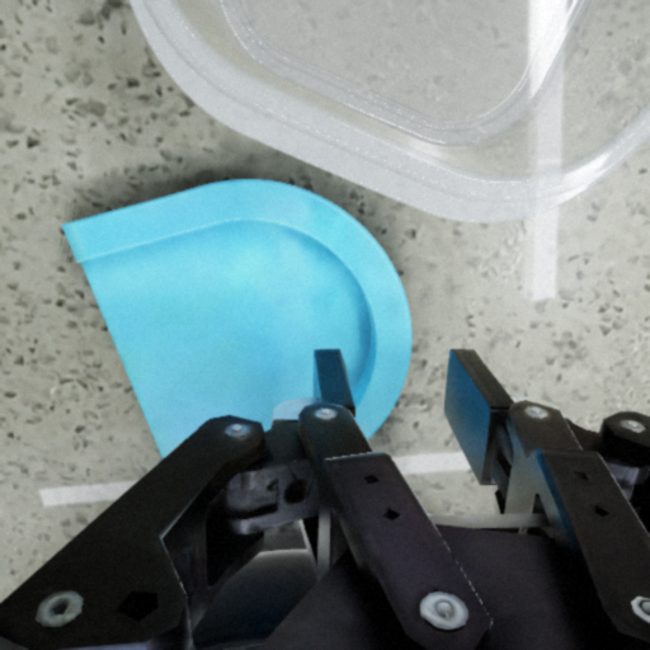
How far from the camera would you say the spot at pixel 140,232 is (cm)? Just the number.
17.9
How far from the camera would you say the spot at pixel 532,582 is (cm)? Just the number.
8.3
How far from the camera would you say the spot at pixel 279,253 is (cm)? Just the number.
19.3
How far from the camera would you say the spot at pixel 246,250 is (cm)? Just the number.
19.2
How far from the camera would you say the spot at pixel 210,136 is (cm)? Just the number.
18.3
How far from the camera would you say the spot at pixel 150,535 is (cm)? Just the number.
8.6
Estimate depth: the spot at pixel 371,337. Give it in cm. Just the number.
20.3
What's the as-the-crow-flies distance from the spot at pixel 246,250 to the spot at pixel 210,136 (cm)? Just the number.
3.8
